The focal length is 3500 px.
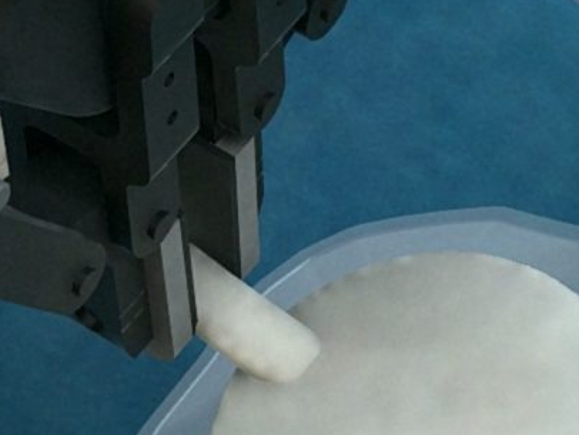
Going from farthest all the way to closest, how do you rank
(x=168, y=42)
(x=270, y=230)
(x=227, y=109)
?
(x=270, y=230)
(x=227, y=109)
(x=168, y=42)

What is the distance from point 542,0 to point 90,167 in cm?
26.9

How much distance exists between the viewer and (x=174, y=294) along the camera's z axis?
556 mm

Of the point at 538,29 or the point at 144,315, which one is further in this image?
the point at 538,29

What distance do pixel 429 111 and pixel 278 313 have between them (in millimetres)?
203

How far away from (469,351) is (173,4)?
99mm

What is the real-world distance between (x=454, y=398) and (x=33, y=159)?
77 millimetres

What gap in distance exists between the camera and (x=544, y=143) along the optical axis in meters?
0.76

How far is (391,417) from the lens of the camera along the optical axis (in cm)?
55.2

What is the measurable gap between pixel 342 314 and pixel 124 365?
0.555 feet

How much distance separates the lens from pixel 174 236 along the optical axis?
0.55m

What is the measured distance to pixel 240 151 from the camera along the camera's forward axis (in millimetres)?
550

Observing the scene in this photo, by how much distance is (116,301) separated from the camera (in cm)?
54.9

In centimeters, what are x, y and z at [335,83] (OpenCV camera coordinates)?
(1.0, -3.0, 77.3)

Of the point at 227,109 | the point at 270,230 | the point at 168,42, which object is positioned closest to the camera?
the point at 168,42

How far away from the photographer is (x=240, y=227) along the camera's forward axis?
22.25 inches

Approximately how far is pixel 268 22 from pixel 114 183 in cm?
3.3

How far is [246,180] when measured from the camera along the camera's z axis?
558 mm

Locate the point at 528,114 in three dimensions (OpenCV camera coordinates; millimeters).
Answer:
(52, -22, 766)

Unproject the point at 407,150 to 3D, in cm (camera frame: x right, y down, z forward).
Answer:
(2.6, -1.5, 76.2)

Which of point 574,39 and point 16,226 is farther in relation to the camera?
point 574,39

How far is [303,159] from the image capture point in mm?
762

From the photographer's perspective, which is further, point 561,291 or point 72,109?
point 561,291
